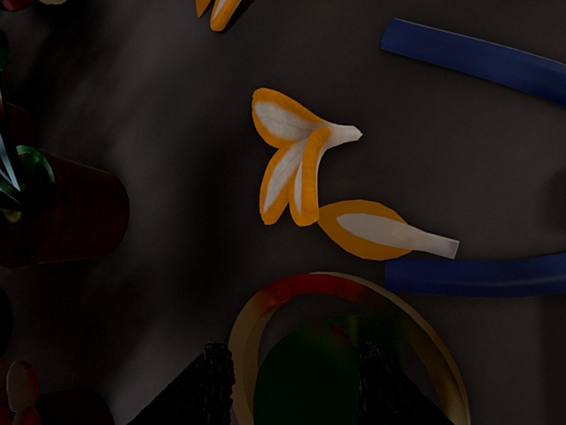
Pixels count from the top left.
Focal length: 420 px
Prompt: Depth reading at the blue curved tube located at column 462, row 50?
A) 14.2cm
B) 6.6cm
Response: A)

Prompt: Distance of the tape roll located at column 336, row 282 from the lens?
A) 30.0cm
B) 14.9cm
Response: B)

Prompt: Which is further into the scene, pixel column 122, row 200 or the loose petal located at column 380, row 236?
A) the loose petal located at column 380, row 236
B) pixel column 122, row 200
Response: B)

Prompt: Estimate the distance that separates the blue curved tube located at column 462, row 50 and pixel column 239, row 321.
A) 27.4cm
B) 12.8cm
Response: B)

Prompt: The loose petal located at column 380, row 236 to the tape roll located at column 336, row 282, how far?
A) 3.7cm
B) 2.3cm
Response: B)

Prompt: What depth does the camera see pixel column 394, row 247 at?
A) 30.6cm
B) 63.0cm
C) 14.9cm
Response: C)

